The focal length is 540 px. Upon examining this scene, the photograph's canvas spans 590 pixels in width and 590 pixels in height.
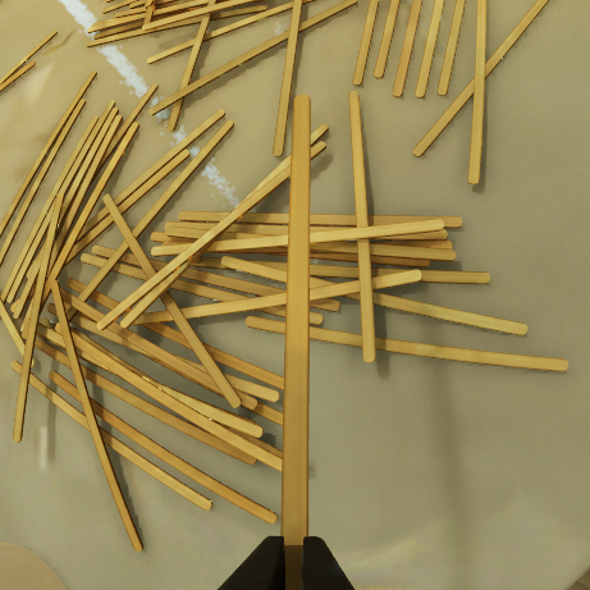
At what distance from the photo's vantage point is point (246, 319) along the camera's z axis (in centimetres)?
23.0

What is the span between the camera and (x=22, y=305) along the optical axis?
10.41 inches

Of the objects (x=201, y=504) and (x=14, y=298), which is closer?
(x=201, y=504)

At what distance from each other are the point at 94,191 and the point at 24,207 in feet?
0.18

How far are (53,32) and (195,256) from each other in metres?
0.24

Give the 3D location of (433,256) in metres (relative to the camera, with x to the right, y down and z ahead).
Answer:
(0.055, -0.014, 0.209)

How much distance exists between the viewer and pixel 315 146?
23.8cm

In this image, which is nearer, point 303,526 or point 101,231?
point 303,526

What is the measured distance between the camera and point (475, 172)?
0.702 ft

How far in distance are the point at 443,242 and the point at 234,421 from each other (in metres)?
0.11

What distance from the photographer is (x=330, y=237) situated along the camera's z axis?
0.22m

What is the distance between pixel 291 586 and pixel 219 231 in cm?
16.7

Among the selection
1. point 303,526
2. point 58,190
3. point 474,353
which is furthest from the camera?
point 58,190

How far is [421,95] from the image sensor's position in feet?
0.77

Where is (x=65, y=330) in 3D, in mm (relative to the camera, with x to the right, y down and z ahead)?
(-108, 20, 240)

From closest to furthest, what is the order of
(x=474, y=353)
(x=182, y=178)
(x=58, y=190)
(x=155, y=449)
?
(x=474, y=353) → (x=155, y=449) → (x=182, y=178) → (x=58, y=190)

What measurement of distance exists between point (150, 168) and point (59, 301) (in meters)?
0.08

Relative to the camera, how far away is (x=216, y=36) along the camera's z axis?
0.28 m

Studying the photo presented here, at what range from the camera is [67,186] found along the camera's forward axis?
0.28 meters

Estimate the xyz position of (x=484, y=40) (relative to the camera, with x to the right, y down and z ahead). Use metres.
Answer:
(0.094, -0.123, 0.231)

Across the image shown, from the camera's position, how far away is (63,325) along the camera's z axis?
9.49 inches

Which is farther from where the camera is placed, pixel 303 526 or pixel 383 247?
pixel 383 247

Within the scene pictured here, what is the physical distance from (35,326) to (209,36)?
18.9 centimetres
